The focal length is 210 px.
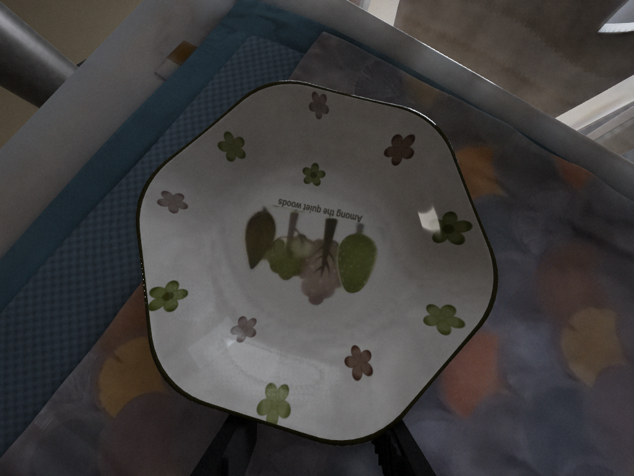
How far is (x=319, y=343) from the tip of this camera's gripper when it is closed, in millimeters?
44

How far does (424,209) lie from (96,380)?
26.3 cm

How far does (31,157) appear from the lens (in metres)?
0.187

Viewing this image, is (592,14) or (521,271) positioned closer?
(521,271)

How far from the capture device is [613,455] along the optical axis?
5.72 inches

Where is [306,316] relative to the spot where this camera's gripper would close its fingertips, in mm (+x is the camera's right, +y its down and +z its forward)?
(-6, -60, 9)

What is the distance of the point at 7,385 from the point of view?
0.158 metres

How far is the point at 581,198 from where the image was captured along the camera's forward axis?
6.73 inches

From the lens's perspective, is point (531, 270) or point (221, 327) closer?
point (221, 327)

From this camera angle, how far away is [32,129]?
7.52 inches

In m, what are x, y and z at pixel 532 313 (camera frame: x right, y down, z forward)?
(0.164, 0.057, 0.162)

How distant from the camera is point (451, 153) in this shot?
5.01 inches

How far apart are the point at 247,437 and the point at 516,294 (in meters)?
0.206

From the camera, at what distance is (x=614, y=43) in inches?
7.89

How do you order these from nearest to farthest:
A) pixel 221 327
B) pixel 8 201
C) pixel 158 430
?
pixel 221 327, pixel 158 430, pixel 8 201

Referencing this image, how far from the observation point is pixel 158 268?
4.80 inches

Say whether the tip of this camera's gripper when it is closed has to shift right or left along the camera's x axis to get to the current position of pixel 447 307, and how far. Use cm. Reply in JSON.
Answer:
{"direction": "right", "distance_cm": 7.7}

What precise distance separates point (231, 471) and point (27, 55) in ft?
2.417

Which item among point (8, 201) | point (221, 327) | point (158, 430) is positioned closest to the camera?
point (221, 327)

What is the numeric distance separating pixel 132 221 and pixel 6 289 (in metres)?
0.110

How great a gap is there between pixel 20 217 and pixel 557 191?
446 millimetres

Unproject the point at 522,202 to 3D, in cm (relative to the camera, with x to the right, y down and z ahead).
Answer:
(16.7, -2.9, 17.3)

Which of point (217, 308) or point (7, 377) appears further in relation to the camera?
point (7, 377)

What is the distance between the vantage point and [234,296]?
0.142m

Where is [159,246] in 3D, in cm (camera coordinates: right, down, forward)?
(-9.2, 0.5, 12.5)

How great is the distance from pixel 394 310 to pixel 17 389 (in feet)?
0.923

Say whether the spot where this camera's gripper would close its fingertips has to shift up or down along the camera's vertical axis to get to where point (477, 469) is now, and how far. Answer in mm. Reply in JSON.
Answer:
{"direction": "down", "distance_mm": 47}
